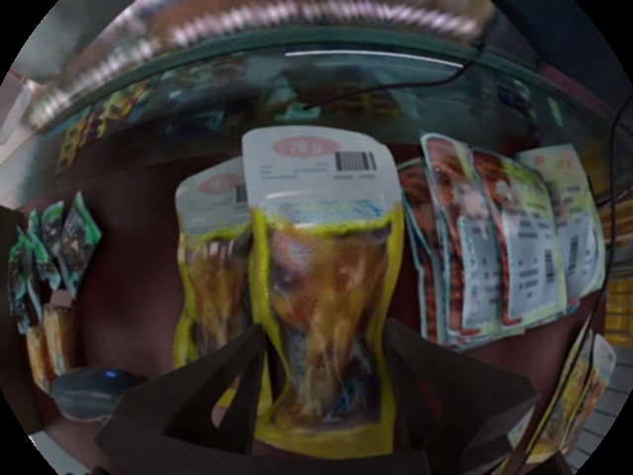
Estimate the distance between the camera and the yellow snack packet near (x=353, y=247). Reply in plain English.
In this image, the depth of the yellow snack packet near (x=353, y=247) is roughly 10.3 centimeters.
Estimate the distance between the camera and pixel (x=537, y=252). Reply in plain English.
In this image, the depth of pixel (x=537, y=252) is roughly 12.7 centimeters.
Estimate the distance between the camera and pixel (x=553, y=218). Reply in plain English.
In this image, the depth of pixel (x=553, y=218) is roughly 13.9 centimeters.
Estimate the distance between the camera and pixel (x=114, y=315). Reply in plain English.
In this image, the depth of pixel (x=114, y=315) is roughly 15.4 centimeters.
